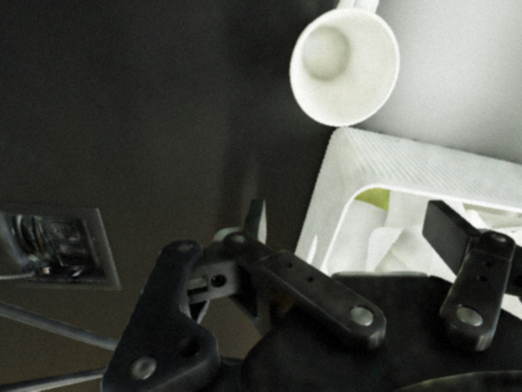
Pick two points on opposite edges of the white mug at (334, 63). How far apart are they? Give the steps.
Actual span ≈ 8.1 cm
Endpoints: (290, 63), (399, 63)
Span in pixels = 399 − 290 = 109 px
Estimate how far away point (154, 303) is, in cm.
8.2
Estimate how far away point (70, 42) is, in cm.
29.9
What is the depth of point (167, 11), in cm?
28.9
